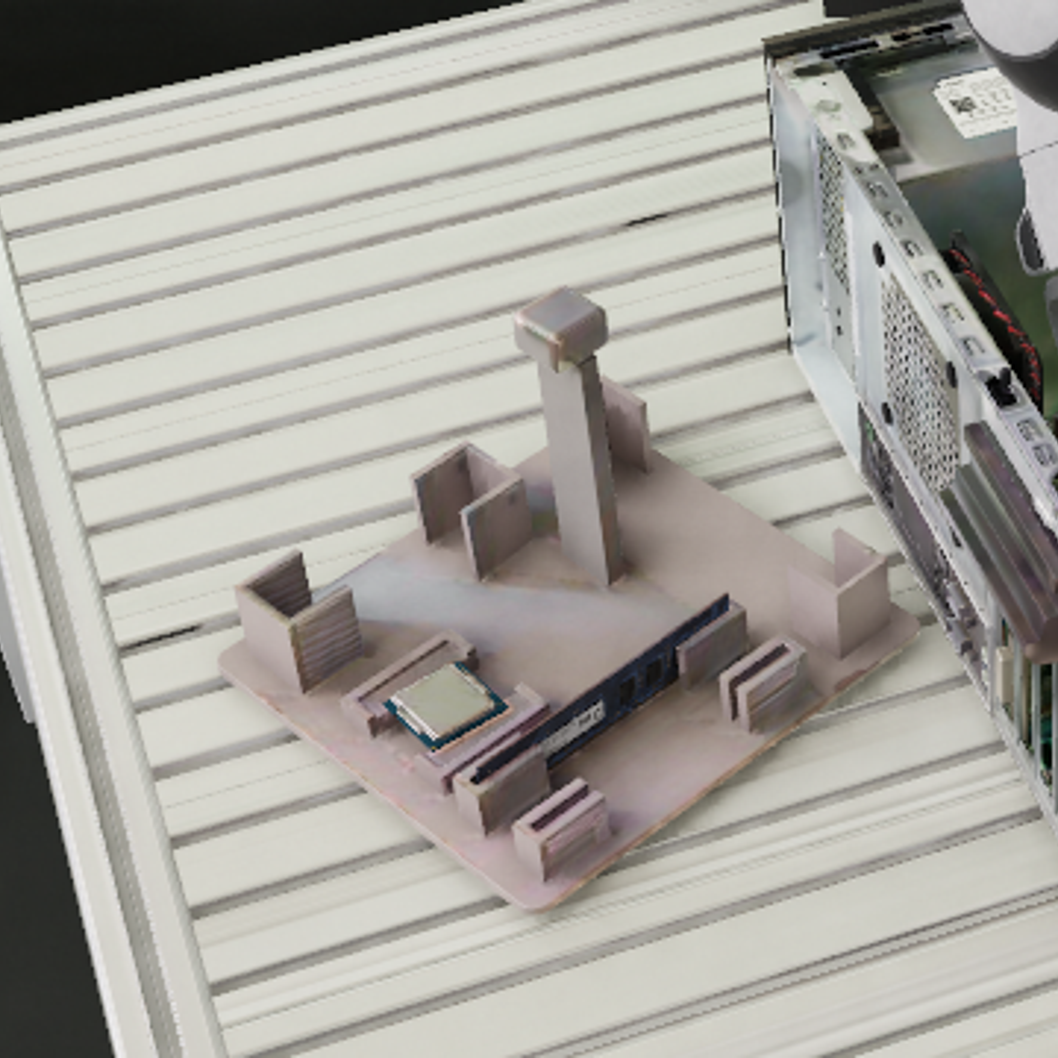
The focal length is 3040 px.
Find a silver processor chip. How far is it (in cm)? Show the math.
Location: (442, 712)
Edge pixels: (405, 728), (484, 683)
Size in pixels = sqrt((484 - 405)^2 + (728 - 683)^2) = 91 px
Real size ≈ 3.7 cm
Depth = focal length * real size / size in pixels = 3040 * 3.7 / 91 = 123.6 cm
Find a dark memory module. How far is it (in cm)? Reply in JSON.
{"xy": [621, 700], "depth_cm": 122.9}
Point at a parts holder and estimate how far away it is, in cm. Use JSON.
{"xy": [489, 562], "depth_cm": 130.3}
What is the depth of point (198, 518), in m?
1.352
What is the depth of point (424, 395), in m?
1.411
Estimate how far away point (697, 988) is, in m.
1.145
